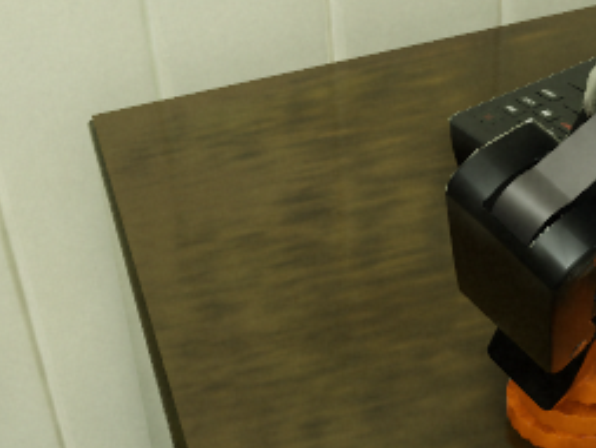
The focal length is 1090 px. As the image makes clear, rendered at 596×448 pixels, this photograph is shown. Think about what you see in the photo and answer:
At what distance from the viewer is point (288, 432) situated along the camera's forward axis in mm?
308

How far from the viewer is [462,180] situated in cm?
19.7

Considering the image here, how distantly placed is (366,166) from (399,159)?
13mm

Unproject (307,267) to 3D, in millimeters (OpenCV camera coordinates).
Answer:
(3, 15, 369)

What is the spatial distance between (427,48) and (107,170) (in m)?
0.16

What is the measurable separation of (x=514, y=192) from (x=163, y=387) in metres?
0.16

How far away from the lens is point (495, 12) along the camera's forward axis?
1.723ft

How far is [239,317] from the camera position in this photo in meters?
0.35

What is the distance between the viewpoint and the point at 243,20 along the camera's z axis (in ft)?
1.60

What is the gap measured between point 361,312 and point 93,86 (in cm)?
19.6

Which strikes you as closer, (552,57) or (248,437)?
(248,437)

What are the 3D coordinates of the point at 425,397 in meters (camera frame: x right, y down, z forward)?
(0.035, 0.049, 0.316)

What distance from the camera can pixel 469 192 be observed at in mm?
196

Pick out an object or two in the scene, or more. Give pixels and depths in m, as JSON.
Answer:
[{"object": "orange disc", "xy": [519, 423], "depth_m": 0.300}]

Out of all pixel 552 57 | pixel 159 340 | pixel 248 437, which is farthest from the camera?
pixel 552 57

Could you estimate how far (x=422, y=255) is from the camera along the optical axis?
1.213ft

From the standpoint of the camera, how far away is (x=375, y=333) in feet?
1.11
